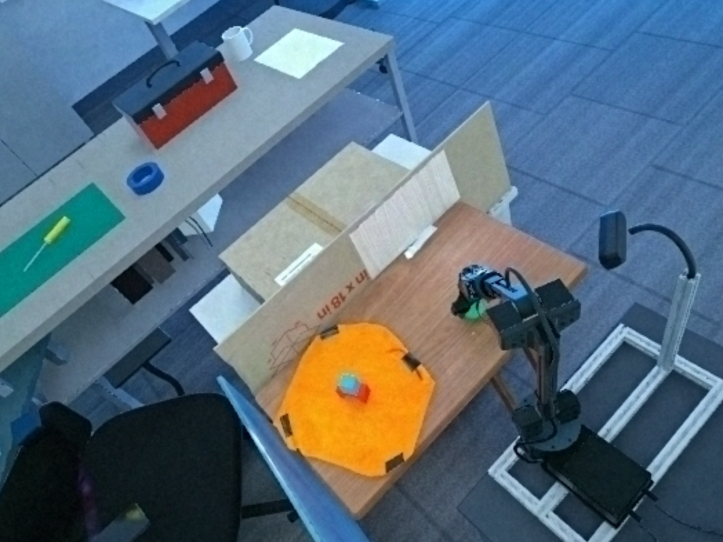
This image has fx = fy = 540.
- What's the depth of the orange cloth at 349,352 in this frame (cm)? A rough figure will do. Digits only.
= 114
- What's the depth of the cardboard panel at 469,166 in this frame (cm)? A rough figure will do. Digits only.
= 130
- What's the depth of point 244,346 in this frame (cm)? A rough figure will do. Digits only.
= 108
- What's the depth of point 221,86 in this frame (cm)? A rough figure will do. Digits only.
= 181
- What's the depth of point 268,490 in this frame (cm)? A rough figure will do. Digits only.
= 175
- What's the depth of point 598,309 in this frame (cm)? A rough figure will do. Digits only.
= 181
